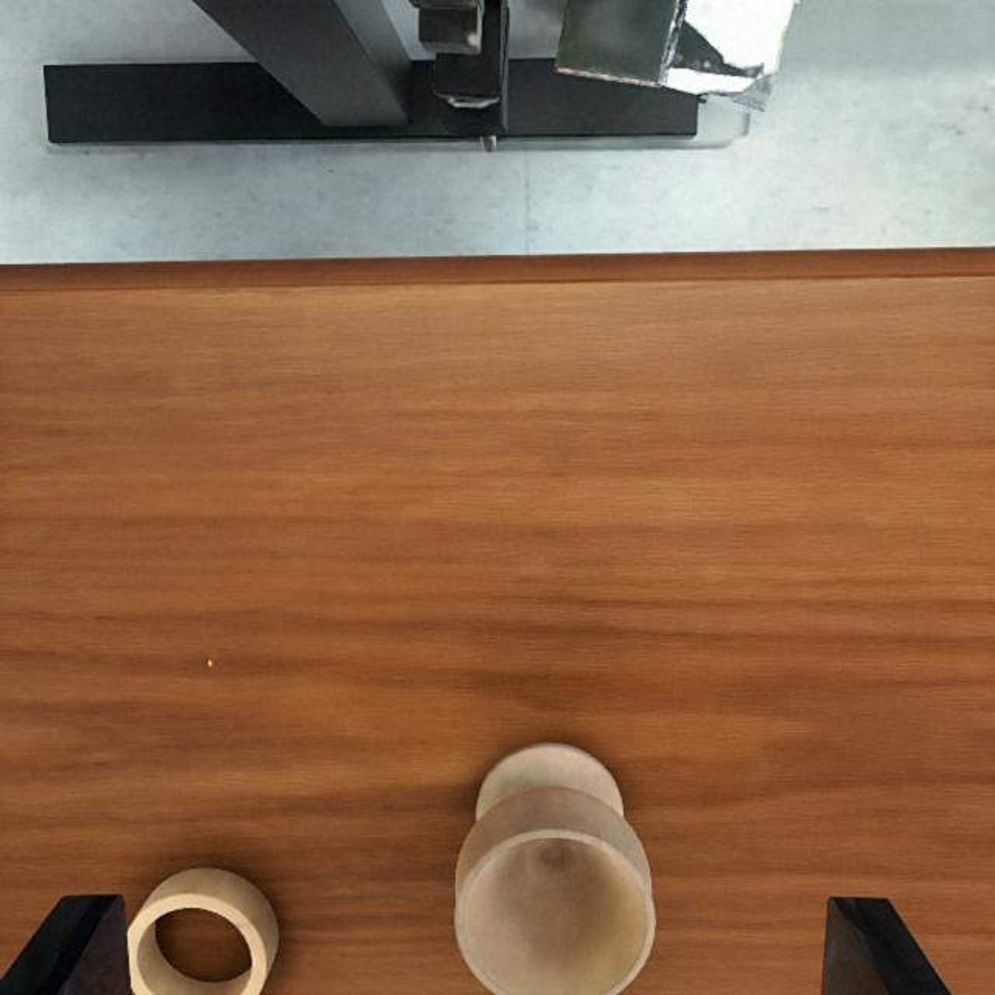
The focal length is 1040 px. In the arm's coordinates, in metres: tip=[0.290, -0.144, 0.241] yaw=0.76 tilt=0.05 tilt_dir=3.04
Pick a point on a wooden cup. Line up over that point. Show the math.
Wooden cup: pixel (544, 891)
Going straight down, the gripper lands at: (502, 608)
Gap right in the picture: about 0.012 m
Gap up in the picture: about -0.066 m
Picture right, in the arm's axes = (cos(yaw), sin(yaw)) = (cos(0.76), sin(0.76)) = (0.725, 0.689)
Picture up, in the arm's axes = (-sin(yaw), cos(yaw)) = (-0.689, 0.725)
Move = gap right * picture right + gap up * picture up = 0.012 * (0.725, 0.689) + (-0.066) * (-0.689, 0.725) = (0.054, -0.040) m
Goal = tip + move = (0.290, -0.144) + (0.054, -0.040) = (0.344, -0.184) m
Distance to move = sqrt(0.054^2 + (-0.040)^2) = 0.067 m
Lined up to begin with (within 0.02 m)? 0.067 >= 0.02, so no
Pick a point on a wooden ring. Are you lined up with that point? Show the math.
Wooden ring: pixel (154, 977)
Going straight down, the gripper lands at: (502, 608)
Gap right in the picture: about -0.100 m
Gap up in the picture: about -0.107 m
Picture right, in the arm's axes = (cos(yaw), sin(yaw)) = (cos(0.76), sin(0.76)) = (0.725, 0.689)
Picture up, in the arm's axes = (-sin(yaw), cos(yaw)) = (-0.689, 0.725)
Move = gap right * picture right + gap up * picture up = -0.100 * (0.725, 0.689) + (-0.107) * (-0.689, 0.725) = (0.001, -0.146) m
Goal = tip + move = (0.290, -0.144) + (0.001, -0.146) = (0.291, -0.290) m
Distance to move = sqrt(0.001^2 + (-0.146)^2) = 0.146 m
Lined up (within 0.02 m)? 0.146 >= 0.02, so no
